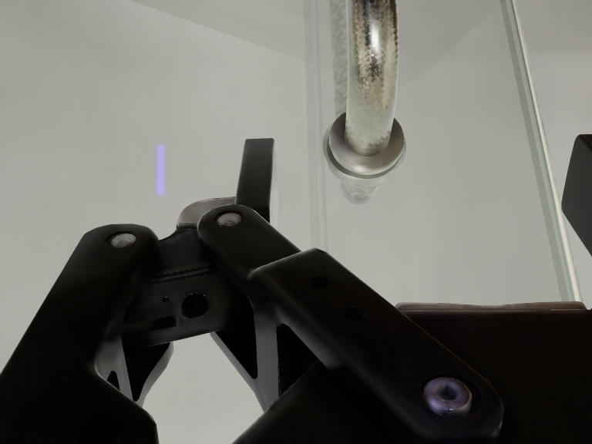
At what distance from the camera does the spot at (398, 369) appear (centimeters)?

7.9 centimeters

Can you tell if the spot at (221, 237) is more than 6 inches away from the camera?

nope

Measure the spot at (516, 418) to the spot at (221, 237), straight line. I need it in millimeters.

56 millimeters

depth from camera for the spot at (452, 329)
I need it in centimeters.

9.6 centimeters

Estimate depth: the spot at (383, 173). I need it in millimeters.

275 millimeters

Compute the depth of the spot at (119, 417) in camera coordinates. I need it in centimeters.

7.8 centimeters

